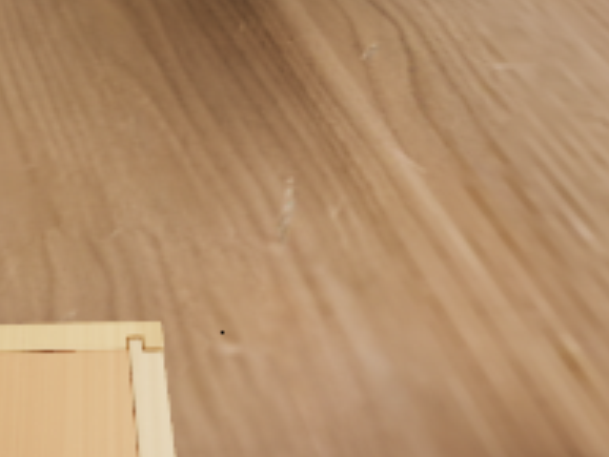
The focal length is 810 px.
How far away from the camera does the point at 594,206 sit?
326 millimetres

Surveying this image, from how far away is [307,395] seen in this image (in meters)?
0.251

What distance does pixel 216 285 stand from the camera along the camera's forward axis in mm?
266

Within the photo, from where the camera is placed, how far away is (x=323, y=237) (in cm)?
28.9

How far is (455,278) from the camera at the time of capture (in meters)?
0.291

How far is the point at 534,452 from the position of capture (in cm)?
25.9

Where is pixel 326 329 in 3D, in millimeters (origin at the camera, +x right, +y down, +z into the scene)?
(3, 31, 267)

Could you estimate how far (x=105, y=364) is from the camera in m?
0.145

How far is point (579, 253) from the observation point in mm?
310

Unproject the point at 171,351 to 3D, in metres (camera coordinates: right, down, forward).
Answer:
(-0.042, 0.038, 0.247)

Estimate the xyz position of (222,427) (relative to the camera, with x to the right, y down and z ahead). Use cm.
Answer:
(-2.6, 5.7, 23.7)

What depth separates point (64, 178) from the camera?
0.278m
